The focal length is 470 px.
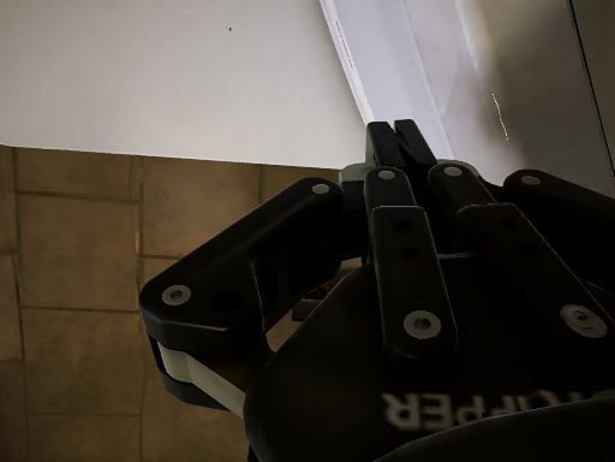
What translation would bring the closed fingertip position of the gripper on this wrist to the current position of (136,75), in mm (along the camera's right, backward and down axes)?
(-193, -280, -119)

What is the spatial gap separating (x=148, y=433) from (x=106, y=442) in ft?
0.413

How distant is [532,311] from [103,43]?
0.467 metres

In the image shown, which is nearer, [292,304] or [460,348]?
[460,348]

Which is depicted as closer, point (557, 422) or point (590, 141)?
point (557, 422)

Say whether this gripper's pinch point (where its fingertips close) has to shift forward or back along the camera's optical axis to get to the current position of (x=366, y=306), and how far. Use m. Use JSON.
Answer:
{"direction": "back", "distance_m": 0.080}

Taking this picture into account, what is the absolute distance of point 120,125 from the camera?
1.498 ft

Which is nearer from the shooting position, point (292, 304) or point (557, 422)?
point (557, 422)

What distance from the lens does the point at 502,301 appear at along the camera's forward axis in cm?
8.7

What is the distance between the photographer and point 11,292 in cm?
125.5

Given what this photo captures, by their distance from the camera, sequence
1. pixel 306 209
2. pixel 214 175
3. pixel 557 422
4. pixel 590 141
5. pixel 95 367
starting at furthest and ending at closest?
1. pixel 95 367
2. pixel 214 175
3. pixel 590 141
4. pixel 306 209
5. pixel 557 422

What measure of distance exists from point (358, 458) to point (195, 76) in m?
0.442

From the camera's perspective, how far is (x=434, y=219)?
0.128 metres

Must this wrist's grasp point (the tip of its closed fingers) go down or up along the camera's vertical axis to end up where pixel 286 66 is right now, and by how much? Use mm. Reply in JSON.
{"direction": "up", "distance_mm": 129}

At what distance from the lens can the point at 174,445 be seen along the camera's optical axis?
4.569ft

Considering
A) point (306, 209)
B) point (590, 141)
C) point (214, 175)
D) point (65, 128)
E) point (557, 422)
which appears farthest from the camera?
point (214, 175)

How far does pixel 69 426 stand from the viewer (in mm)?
1357

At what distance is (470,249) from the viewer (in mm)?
104

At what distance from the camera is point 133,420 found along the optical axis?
136.5 centimetres

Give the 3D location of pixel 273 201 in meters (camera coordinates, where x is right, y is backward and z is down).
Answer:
(-0.008, -0.114, -0.007)

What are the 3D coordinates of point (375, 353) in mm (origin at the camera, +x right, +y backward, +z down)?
(11, -78, 21)

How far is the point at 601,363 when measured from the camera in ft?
0.235

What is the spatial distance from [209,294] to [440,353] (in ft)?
0.139

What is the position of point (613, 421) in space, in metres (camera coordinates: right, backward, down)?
(0.026, -0.040, 0.016)

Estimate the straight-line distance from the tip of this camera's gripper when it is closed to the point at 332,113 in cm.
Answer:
31.2

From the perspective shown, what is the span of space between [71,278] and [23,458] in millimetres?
590

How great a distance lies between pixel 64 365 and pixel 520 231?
1468mm
